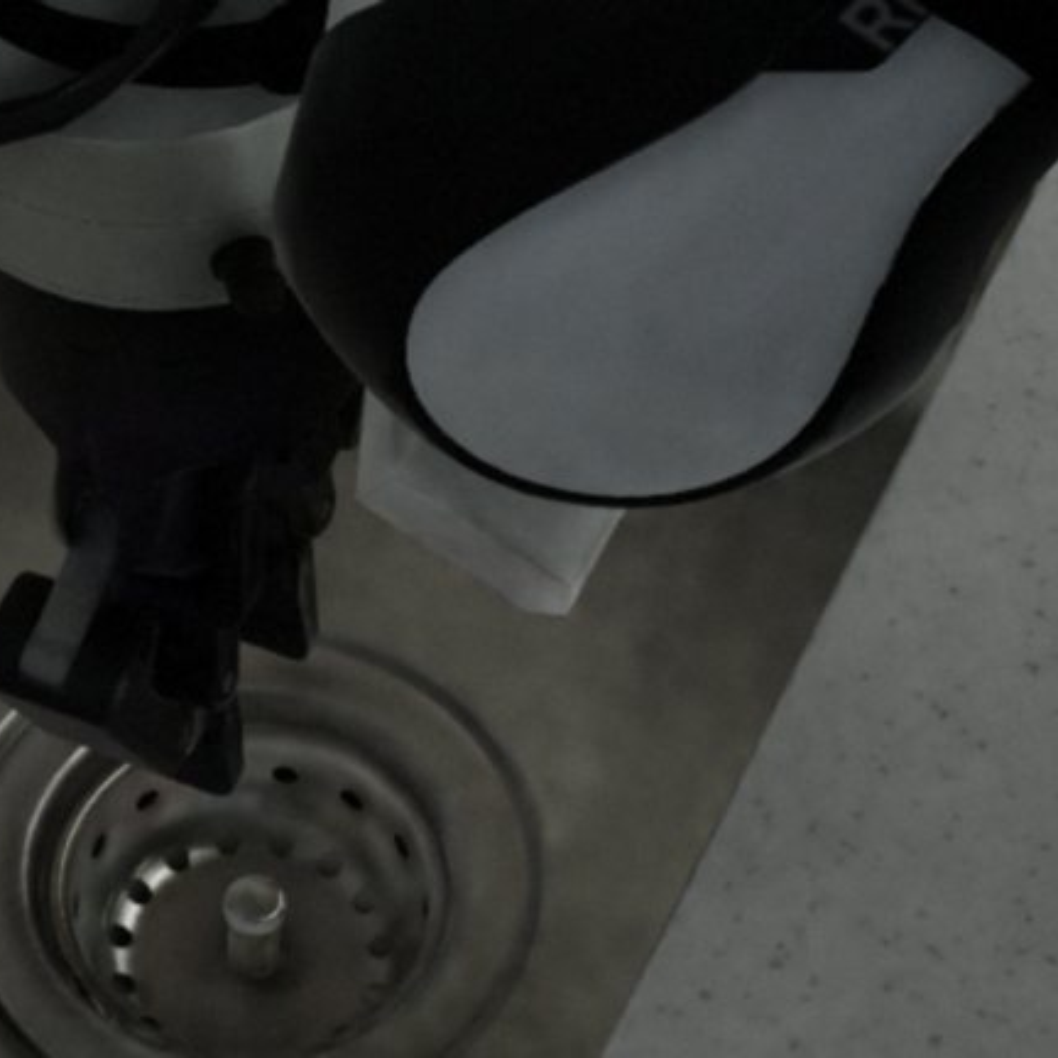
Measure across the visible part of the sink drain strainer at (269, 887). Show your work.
Physical size ≈ 8.1 cm
Edge pixels: (51, 887), (450, 887)
Size in the image = 450 − 51 = 399 px
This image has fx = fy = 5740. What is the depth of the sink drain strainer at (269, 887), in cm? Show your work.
Distance from the camera = focal length × physical size ÷ size in the image = 5740 × 8.1 ÷ 399 = 116.5 cm
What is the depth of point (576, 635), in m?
1.19
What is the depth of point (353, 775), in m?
1.18
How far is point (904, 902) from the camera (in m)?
0.98
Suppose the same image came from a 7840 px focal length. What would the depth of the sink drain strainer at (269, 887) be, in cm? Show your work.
Distance from the camera = focal length × physical size ÷ size in the image = 7840 × 8.1 ÷ 399 = 159.2 cm
